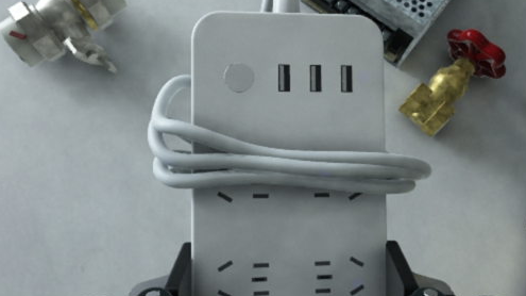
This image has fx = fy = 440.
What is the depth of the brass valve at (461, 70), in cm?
30.4
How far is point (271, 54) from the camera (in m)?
0.19
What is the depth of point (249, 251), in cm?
18.6
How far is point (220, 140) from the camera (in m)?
0.18
